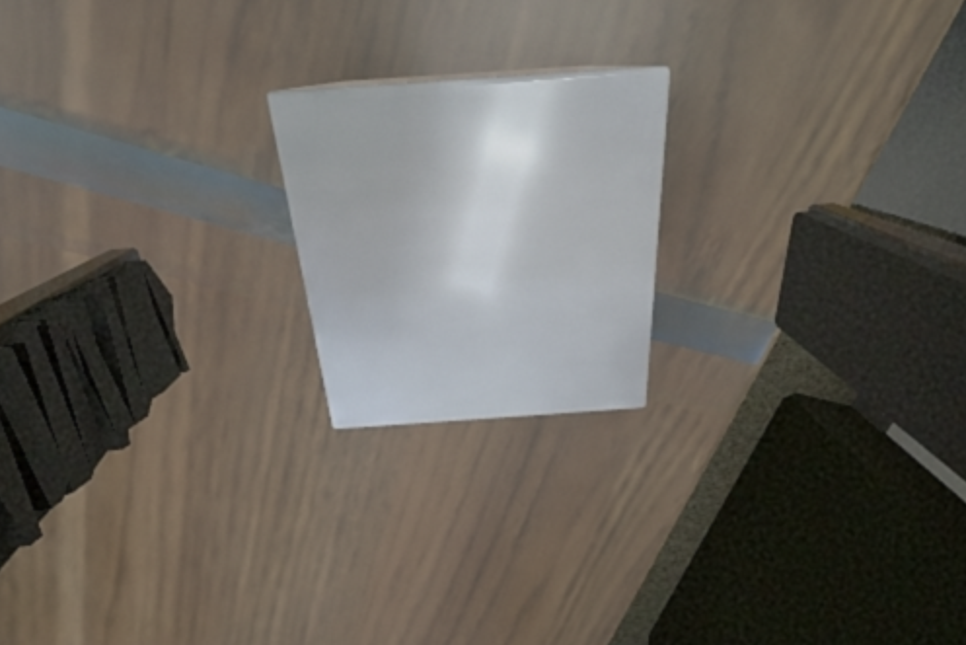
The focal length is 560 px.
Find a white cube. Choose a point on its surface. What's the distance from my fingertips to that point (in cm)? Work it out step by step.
Where the fingertips would meet: at (479, 289), depth ~ 8.8 cm
White cube: at (478, 299), depth ~ 10.5 cm
Ahead = object depth - fingertip depth = 10.5 - 8.8 = 1.7 cm
Right of the fingertips ~ 0.0 cm
Down from the fingertips ~ 0.1 cm
Straight-line distance = sqrt(ahead**2 + right**2 + down**2) = sqrt(1.7**2 + 0.0**2 + 0.1**2) = 1.7 cm
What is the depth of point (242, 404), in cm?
18.8
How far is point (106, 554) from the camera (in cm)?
21.3
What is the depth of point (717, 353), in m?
0.187
